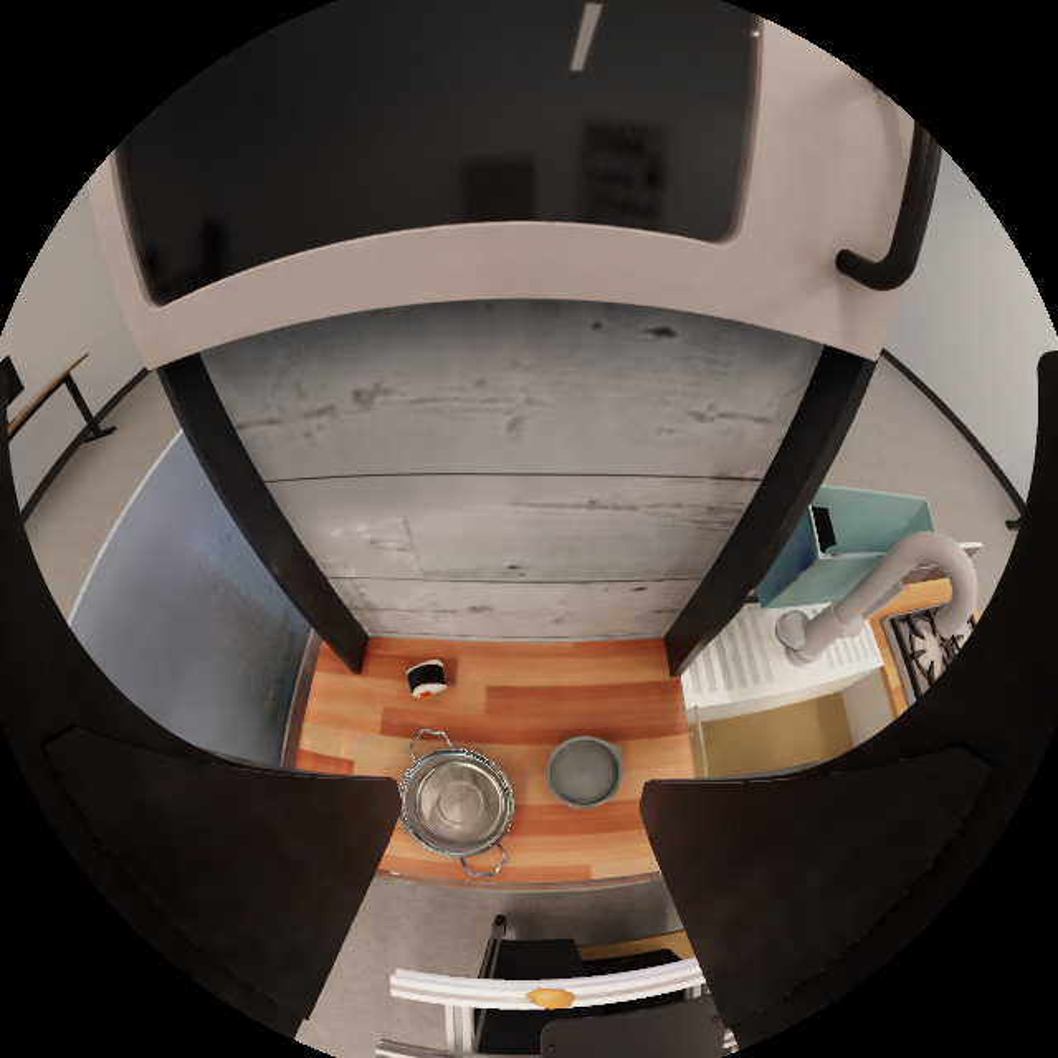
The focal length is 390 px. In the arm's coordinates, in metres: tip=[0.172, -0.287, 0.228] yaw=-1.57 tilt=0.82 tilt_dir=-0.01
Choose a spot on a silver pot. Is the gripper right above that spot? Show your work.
Silver pot: at (452, 784)
Going straight down, the gripper lands at: (524, 798)
Offset right in the image ≈ -0.065 m
Offset up in the image ≈ 0.011 m
Image right, in the arm's axes = (cos(yaw), sin(yaw)) = (cos(-1.57), sin(-1.57)) = (0.001, -1.000)
Image up, in the arm's axes = (-sin(yaw), cos(yaw)) = (1.000, 0.001)
Move = offset right × image right + offset up × image up = -0.065 × (0.001, -1.000) + 0.011 × (1.000, 0.001) = (0.011, 0.065) m
Target = tip + move = (0.172, -0.287) + (0.011, 0.065) = (0.183, -0.222) m
Length of the move = √(0.011² + 0.065²) = 0.066 m
Lined up (within 0.02 m)? 0.066 ≥ 0.02, so no
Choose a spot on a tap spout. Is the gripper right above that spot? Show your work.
Tap spout: at (961, 567)
Going straight down, the gripper lands at: (524, 798)
Offset right in the image ≈ 0.341 m
Offset up in the image ≈ 0.082 m
Image right, in the arm's axes = (cos(yaw), sin(yaw)) = (cos(-1.57), sin(-1.57)) = (0.001, -1.000)
Image up, in the arm's axes = (-sin(yaw), cos(yaw)) = (1.000, 0.001)
Move = offset right × image right + offset up × image up = 0.341 × (0.001, -1.000) + 0.082 × (1.000, 0.001) = (0.082, -0.341) m
Target = tip + move = (0.172, -0.287) + (0.082, -0.341) = (0.254, -0.628) m
Length of the move = √(0.082² + (-0.341)²) = 0.351 m
Lined up (within 0.02 m)? 0.351 ≥ 0.02, so no
